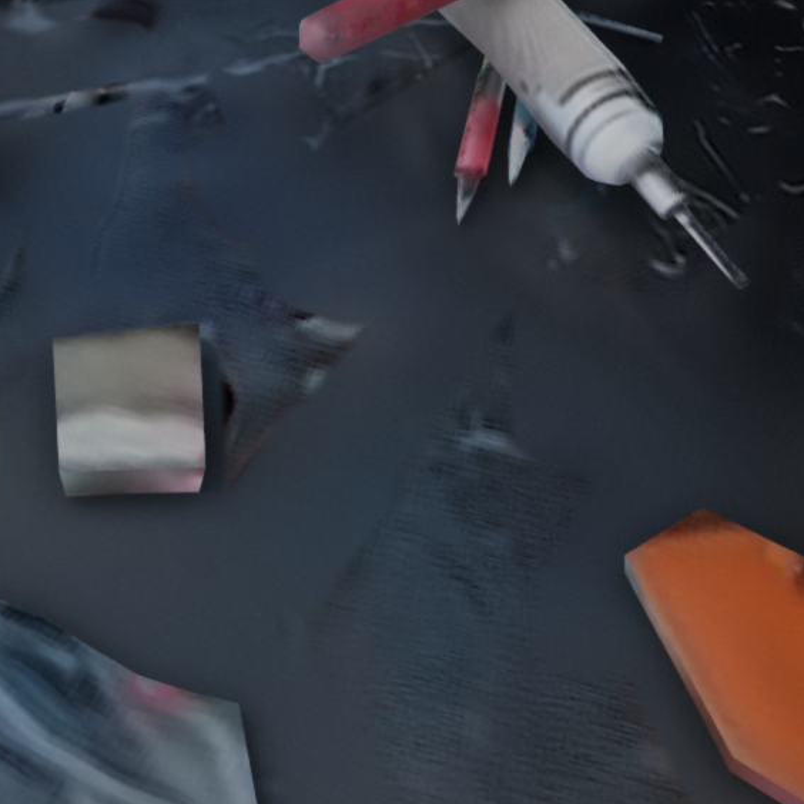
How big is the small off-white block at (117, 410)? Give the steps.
True size: about 2.9 cm
Edge pixels: (57, 413), (202, 407)
Size in pixels = sqrt((202 - 57)^2 + (413 - 407)^2) = 145 px
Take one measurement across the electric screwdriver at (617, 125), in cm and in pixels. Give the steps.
True size: about 2.5 cm
Edge pixels: (574, 163), (649, 98)
Size in pixels = sqrt((649 - 574)^2 + (163 - 98)^2) = 99 px
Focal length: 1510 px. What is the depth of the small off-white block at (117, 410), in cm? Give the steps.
Depth = focal length * true size / size in pixels = 1510 * 2.9 / 145 = 30.2 cm
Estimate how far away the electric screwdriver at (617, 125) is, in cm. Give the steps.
Depth = focal length * true size / size in pixels = 1510 * 2.5 / 99 = 38.1 cm
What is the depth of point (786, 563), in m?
0.304
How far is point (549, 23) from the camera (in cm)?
39.6
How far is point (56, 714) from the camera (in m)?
0.255
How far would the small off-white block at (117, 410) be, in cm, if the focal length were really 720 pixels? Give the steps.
Depth = focal length * true size / size in pixels = 720 * 2.9 / 145 = 14.4 cm
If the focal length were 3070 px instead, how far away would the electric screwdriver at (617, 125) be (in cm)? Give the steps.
Depth = focal length * true size / size in pixels = 3070 * 2.5 / 99 = 77.5 cm
